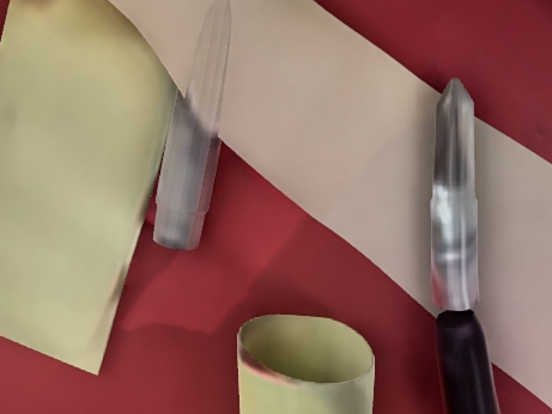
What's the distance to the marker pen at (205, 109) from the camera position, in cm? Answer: 16.7 centimetres
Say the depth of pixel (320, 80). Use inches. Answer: 6.7 inches
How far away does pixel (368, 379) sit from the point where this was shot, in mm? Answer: 166 millimetres
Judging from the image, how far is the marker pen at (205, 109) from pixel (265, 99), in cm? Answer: 1.6 centimetres
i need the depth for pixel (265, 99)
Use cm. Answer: 17.1 centimetres
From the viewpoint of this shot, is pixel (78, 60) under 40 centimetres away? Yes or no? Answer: yes
